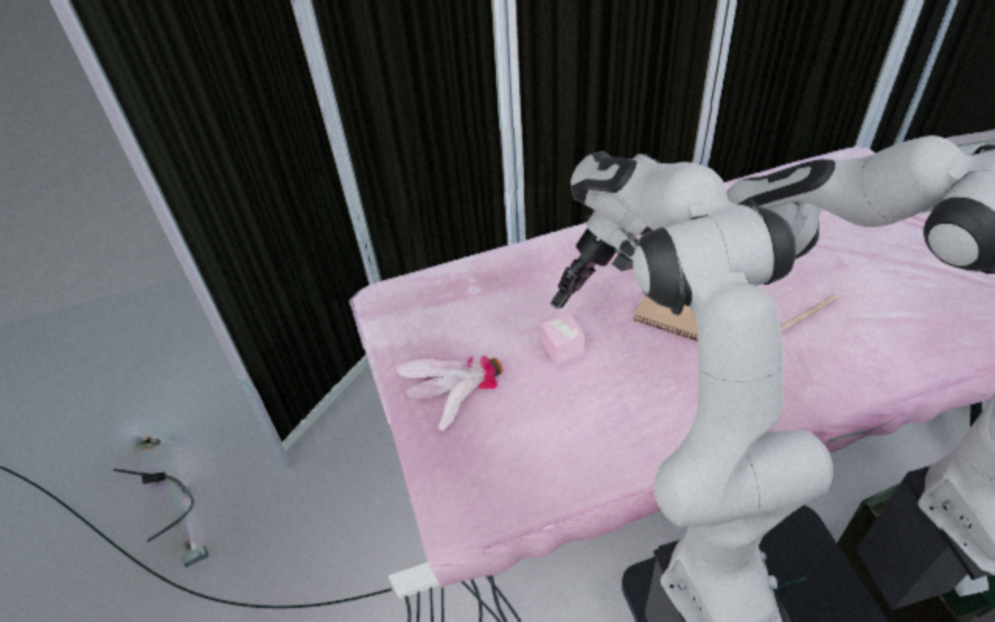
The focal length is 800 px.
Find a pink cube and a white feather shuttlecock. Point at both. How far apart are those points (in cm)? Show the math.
Pink cube: pixel (563, 344), depth ~ 168.1 cm
White feather shuttlecock: pixel (479, 369), depth ~ 169.1 cm
Offset across the image ~ 18.4 cm
Depth offset = 169.1 - 168.1 = 1.0 cm
Distance = sqrt(offset across the image**2 + depth offset**2) = sqrt(18.4**2 + 1.0**2) = 18.4 cm
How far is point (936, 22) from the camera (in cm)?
253.9
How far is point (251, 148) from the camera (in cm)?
179.1
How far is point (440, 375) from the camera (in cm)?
171.6
